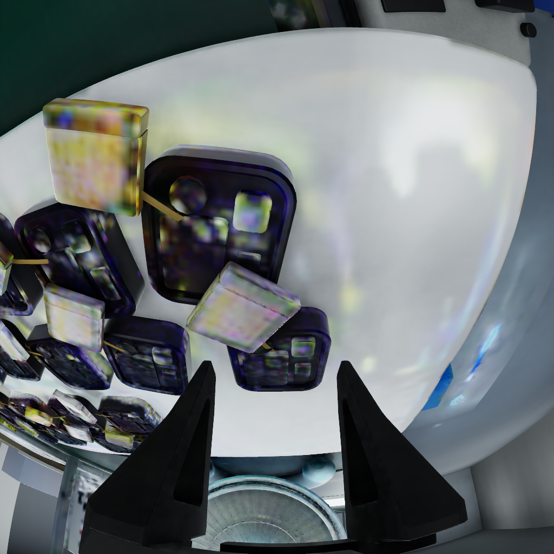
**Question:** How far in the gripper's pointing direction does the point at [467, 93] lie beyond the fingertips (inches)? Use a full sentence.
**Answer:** Depth-wise, along the approach, the point at [467, 93] lies in front of the fingers by 0.4 inches.

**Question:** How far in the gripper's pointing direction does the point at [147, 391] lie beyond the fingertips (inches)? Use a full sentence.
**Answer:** Depth-wise, along the approach, the point at [147, 391] lies in front of the fingers by 0.3 inches.

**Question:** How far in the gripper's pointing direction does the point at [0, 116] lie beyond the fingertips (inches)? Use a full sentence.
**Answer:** Depth-wise, along the approach, the point at [0, 116] lies in front of the fingers by 0.7 inches.

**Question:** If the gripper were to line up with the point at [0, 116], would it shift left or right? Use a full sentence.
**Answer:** Measured against the claw, the point at [0, 116] lies left.

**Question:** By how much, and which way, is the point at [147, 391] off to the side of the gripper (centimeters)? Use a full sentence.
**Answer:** To be in line with the point at [147, 391], the fingertips should slide 8.3 centimeters to the left.

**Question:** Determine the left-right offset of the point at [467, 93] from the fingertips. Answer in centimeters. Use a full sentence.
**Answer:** Seen from the wrist camera, the point at [467, 93] is offset from the fingertips by 5.4 centimeters to the right.

